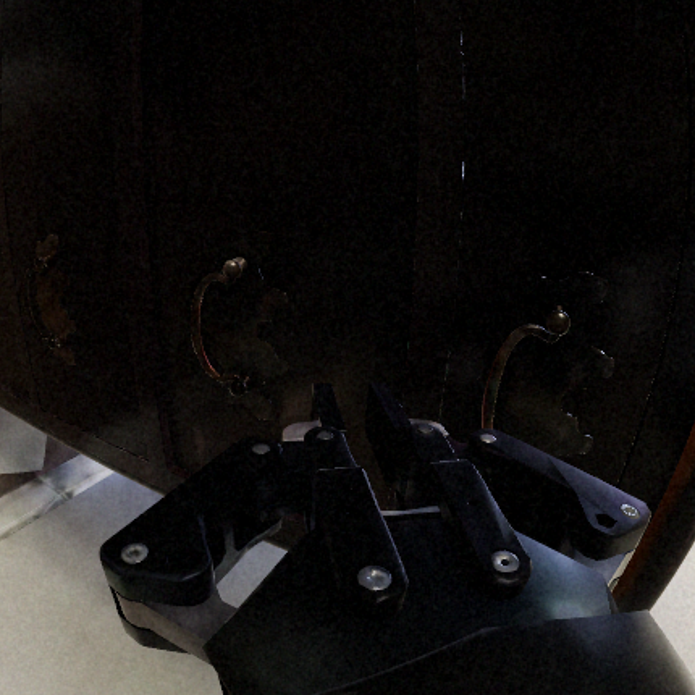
pixel x=42, y=450 distance to camera - 64.4 cm
measured depth of pixel x=265, y=288 - 20.8 cm
measured depth of pixel x=564, y=524 - 11.2 cm
depth margin pixel x=31, y=251 over pixel x=374, y=282 - 8.3 cm
depth reading for pixel x=227, y=336 - 22.6 cm
pixel x=327, y=404 distance to camera - 15.0 cm
true distance pixel x=374, y=282 to pixel x=327, y=404 - 6.3 cm
